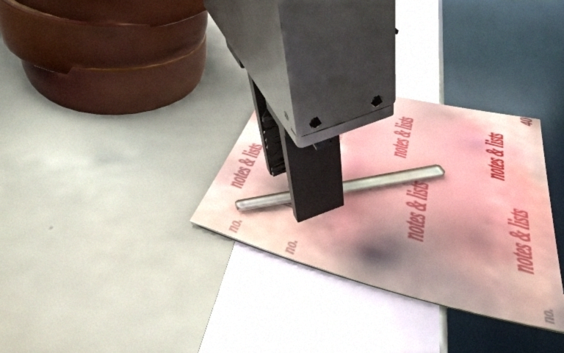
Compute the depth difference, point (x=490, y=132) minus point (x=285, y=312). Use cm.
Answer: ~14.1 cm
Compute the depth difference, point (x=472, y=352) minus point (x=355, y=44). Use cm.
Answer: ~99.2 cm
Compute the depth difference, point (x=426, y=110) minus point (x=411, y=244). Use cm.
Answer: ~11.2 cm
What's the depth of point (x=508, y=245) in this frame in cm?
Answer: ~36.2 cm
